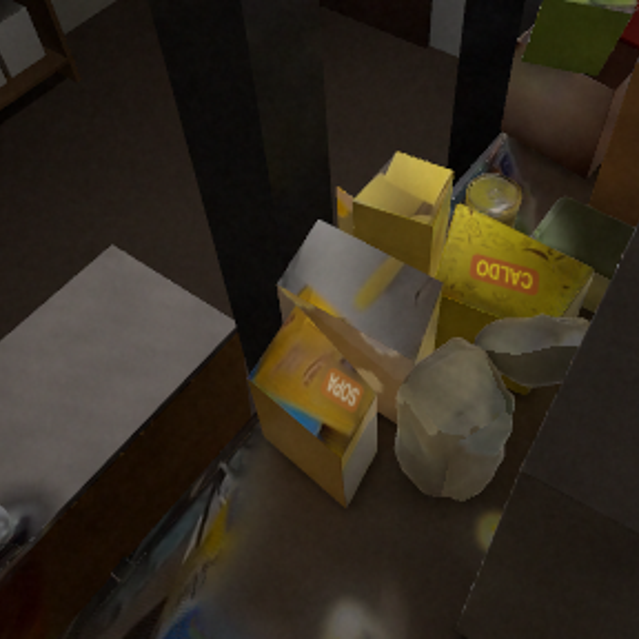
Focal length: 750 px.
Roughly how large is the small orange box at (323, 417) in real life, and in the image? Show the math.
Real size ~ 16.6 cm
Edge pixels: (264, 352), (367, 466)
Apparent size = sqrt((367 - 264)**2 + (466 - 352)**2) = 154 px
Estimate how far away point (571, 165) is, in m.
1.054
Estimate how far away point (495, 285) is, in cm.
79.1
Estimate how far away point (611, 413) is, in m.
0.421
